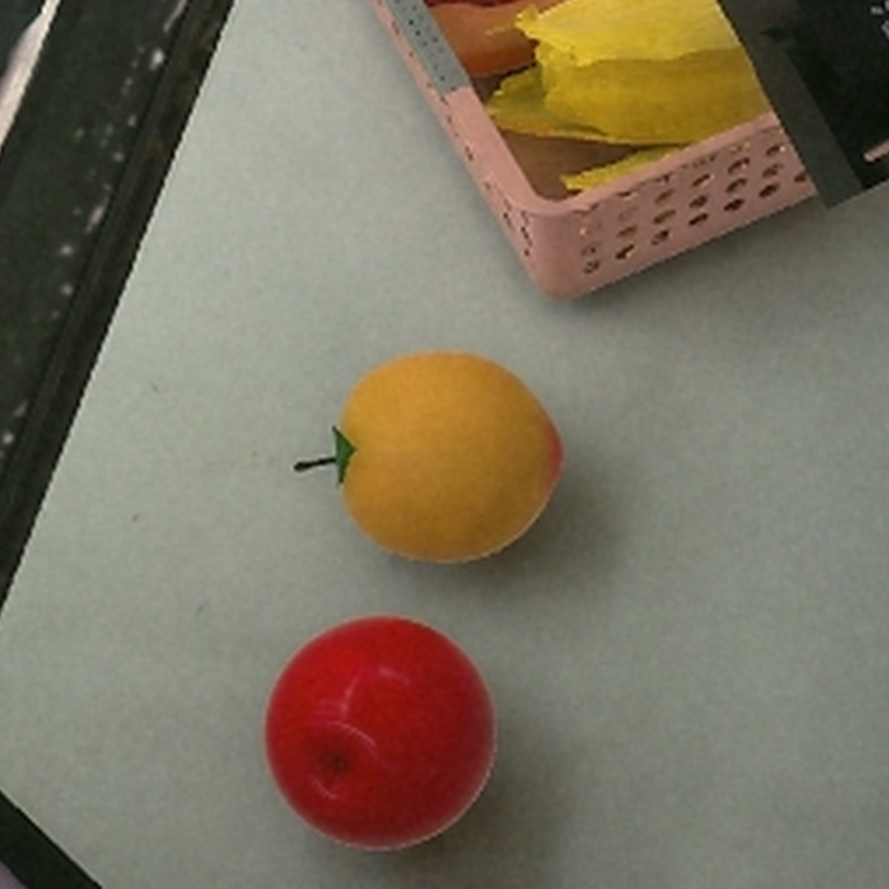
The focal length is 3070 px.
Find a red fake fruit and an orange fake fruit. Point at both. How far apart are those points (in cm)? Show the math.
Red fake fruit: at (369, 687), depth ≈ 101.4 cm
Orange fake fruit: at (456, 442), depth ≈ 106.4 cm
Difference across the image ≈ 8.5 cm
Depth difference = 106.4 − 101.4 = 5.0 cm
Total distance = √(difference across the image² + depth difference²) = √(8.5² + 5.0²) = 9.9 cm
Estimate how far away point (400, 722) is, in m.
1.01
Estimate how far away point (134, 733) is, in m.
1.10
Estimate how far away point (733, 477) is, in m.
1.12
